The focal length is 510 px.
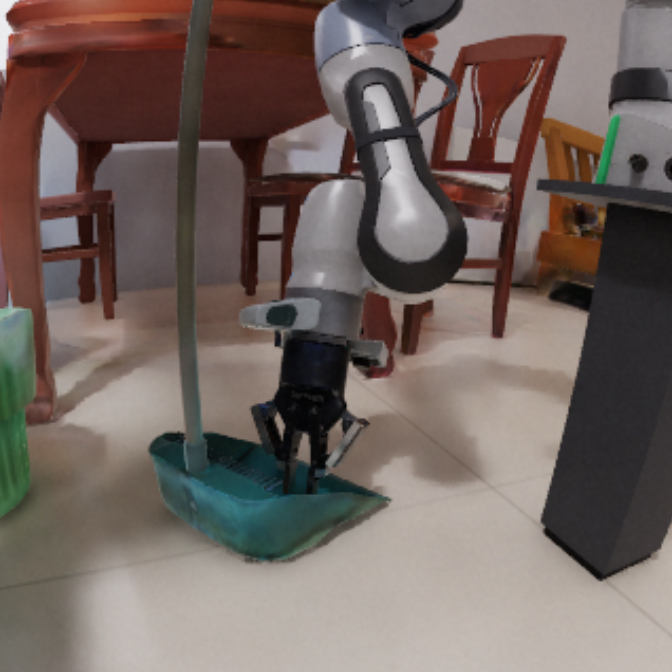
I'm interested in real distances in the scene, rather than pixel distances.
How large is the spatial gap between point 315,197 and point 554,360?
1.003 m

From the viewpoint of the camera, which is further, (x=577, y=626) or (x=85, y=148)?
(x=85, y=148)

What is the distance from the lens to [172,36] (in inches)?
28.86

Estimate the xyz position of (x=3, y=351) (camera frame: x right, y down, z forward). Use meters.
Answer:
(-0.378, -0.006, 0.506)

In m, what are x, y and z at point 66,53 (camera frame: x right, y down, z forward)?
(-0.436, -0.481, 0.685)

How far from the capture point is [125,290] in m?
2.180

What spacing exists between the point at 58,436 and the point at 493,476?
695 millimetres

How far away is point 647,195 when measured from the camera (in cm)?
36.0

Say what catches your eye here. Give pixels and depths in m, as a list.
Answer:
- long handled dustpan (218,497): 0.459 m

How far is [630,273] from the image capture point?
424mm

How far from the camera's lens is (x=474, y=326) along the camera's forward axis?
1641mm

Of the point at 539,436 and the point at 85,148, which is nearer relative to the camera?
the point at 539,436

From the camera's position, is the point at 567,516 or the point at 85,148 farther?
the point at 85,148

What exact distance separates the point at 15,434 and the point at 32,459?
155 millimetres

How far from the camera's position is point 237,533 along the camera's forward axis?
46.7cm

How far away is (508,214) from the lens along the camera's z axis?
54.05 inches

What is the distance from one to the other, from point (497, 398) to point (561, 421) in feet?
0.469

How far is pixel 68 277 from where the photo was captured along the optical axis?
206.6 cm
